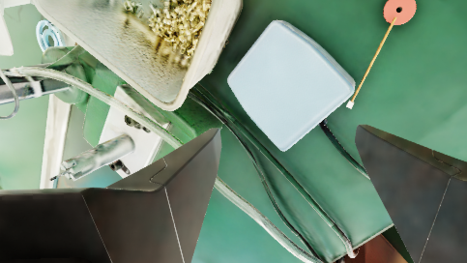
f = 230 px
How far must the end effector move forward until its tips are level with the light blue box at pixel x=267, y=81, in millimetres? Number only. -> 82
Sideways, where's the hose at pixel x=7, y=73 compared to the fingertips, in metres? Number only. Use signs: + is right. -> -0.230
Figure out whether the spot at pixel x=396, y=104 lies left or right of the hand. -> right
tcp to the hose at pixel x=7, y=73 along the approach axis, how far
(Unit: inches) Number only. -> 3.9
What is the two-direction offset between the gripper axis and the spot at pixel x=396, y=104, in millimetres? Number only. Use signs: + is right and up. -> 93, -12
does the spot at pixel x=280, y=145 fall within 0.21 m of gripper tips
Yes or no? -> Yes.
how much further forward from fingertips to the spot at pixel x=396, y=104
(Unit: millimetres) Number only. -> 68
